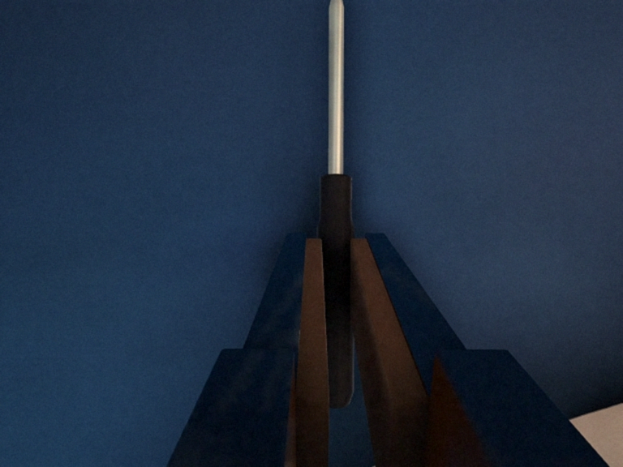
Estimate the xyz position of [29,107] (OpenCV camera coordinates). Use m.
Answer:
(-0.063, -0.028, 0.090)

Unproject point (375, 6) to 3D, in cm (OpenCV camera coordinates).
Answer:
(1.4, -5.0, 8.9)

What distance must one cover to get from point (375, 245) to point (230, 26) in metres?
0.059

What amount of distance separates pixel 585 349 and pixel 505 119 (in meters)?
0.054

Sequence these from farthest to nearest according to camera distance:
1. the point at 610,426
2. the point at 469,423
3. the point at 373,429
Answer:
the point at 610,426 → the point at 373,429 → the point at 469,423

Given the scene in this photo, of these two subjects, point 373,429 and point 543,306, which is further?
point 543,306

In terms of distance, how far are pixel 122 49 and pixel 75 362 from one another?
0.232ft

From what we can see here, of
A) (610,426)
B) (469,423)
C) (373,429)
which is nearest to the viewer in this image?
(469,423)

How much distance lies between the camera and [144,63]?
0.089 m

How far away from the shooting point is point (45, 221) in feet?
0.296

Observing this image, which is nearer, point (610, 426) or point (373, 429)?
point (373, 429)

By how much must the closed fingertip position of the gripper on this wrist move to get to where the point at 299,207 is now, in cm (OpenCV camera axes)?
(-0.7, -1.4, 0.8)

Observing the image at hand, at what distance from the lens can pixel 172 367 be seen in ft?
0.297

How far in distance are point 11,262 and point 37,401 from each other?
3.2 cm

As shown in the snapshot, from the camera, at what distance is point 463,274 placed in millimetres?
90

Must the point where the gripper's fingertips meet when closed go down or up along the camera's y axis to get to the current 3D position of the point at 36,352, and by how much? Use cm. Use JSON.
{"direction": "down", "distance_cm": 1.9}

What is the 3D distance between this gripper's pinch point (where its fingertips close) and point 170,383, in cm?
4.6

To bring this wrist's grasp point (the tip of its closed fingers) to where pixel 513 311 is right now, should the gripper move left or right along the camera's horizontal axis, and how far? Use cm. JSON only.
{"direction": "right", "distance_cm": 4.0}

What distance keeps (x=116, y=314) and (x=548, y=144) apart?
10.4 centimetres

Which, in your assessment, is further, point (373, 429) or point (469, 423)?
point (373, 429)

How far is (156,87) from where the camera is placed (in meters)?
0.090

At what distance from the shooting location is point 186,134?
0.090m

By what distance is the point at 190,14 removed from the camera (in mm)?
89

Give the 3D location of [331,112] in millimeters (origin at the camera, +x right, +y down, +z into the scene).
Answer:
(4, -24, 80)

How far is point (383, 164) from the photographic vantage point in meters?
0.090

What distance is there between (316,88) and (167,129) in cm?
3.4

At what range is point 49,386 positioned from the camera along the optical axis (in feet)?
0.298
